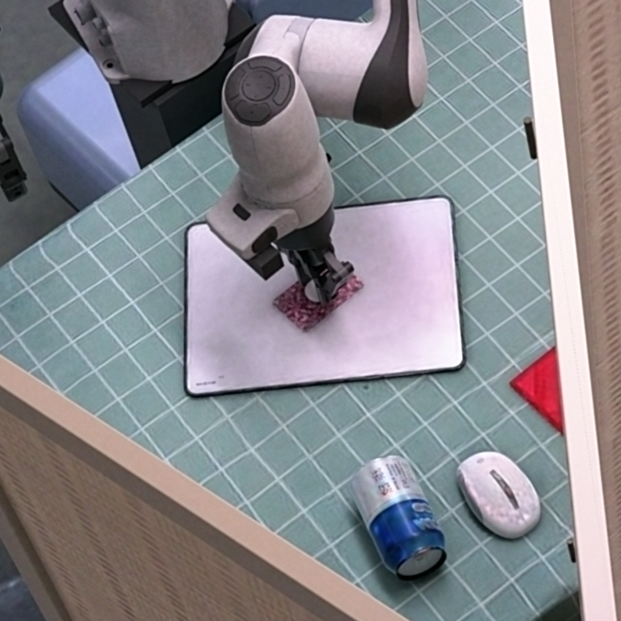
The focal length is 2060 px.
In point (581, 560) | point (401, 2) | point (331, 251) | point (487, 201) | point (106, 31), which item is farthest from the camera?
point (106, 31)

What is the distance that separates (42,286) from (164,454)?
0.269 m

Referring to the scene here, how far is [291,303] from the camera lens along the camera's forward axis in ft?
7.277

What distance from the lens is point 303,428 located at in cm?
213.9

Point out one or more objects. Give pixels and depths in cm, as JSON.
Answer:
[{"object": "white computer mouse", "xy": [496, 472], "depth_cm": 203.3}]

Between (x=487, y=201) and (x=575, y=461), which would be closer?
(x=575, y=461)

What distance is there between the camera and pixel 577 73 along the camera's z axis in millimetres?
1331

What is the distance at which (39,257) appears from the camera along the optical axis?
91.09 inches

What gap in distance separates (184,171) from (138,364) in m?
0.259

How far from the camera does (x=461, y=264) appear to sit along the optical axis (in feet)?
7.284

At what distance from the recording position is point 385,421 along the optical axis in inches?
83.81

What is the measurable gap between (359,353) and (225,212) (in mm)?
239

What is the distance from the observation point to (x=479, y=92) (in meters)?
2.345

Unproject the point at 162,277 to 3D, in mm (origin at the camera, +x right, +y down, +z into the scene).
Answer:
(-163, -36, 2272)

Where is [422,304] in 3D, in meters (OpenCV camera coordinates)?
(0.120, -0.006, 2.194)

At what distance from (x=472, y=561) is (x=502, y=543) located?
3.5 cm

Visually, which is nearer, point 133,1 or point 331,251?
point 331,251

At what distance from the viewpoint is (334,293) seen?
2.150 meters
